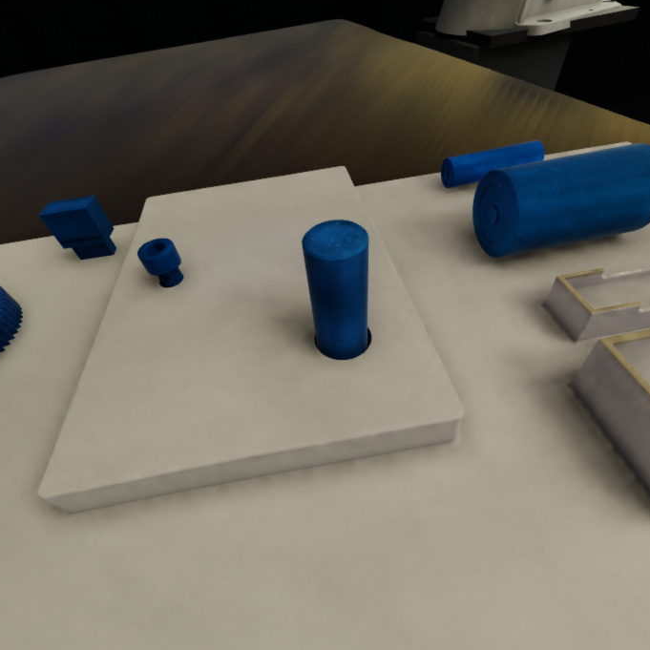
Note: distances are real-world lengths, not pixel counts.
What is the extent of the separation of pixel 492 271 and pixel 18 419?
177 millimetres

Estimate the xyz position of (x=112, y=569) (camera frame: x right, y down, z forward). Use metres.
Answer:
(-0.051, 0.058, 0.082)

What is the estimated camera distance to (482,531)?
0.08 meters

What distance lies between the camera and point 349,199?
16.4 centimetres

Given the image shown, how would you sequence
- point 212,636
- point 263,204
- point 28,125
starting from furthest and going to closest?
point 28,125
point 263,204
point 212,636

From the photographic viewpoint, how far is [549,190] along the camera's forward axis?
0.12 meters

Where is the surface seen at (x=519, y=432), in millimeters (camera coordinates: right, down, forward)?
(53, 30, 97)

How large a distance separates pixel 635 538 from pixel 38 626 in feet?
0.44

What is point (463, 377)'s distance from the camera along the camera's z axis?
0.11 metres

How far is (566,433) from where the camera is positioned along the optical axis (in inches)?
3.76

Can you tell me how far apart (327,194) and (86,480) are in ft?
0.47

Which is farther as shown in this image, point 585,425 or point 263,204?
point 263,204

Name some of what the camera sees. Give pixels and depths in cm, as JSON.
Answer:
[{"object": "blue short cylinder", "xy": [345, 308], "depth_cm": 8.8}, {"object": "blue large cylinder", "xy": [513, 204], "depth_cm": 12.7}]

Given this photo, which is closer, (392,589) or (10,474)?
(392,589)

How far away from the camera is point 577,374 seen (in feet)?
0.33

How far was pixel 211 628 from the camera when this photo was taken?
0.240ft

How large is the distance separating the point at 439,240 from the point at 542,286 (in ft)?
0.15

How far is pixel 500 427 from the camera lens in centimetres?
9.8
